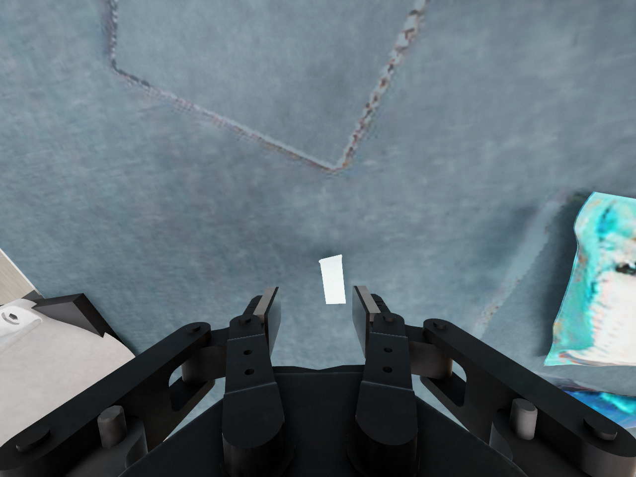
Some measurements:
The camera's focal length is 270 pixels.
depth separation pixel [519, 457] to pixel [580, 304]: 0.152 m
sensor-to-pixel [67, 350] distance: 0.251 m
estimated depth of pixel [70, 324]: 0.264 m
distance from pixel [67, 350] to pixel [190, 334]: 0.253 m
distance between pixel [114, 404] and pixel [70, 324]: 0.280 m
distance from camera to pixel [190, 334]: 0.098 m
